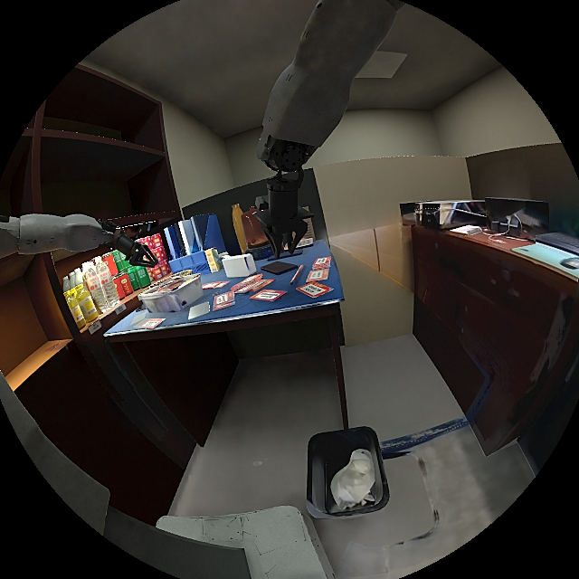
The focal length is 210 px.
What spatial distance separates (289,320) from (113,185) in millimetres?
1504

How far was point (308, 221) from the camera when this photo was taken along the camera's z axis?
112.3cm

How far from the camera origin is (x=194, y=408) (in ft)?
2.954

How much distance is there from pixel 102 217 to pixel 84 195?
7.70 inches

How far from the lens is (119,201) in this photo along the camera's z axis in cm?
104.2

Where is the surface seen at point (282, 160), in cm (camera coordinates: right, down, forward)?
(-1.1, -21.1, 30.5)

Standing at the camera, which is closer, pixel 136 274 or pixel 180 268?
pixel 136 274

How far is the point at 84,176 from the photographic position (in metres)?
0.684

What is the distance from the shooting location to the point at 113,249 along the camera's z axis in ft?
1.689

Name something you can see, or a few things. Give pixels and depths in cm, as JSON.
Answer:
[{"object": "crumpled white tissue", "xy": [355, 490], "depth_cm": 40.4}, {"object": "black trash bin", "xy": [334, 448], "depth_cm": 57.2}, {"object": "blue file box", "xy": [184, 263], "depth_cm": 101.3}, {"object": "white label printer", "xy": [240, 266], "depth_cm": 75.3}]

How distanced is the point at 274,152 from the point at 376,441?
74.5 centimetres

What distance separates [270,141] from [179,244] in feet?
2.998

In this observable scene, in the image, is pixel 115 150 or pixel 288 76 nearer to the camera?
pixel 288 76

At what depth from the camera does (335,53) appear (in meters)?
0.141

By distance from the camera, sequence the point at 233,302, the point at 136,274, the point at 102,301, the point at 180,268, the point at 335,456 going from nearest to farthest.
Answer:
the point at 233,302
the point at 335,456
the point at 102,301
the point at 136,274
the point at 180,268

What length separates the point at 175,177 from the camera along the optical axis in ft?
5.721

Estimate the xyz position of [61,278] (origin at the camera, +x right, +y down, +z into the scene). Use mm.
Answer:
(-1125, -56, 613)

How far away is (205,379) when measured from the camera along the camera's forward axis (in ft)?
3.543
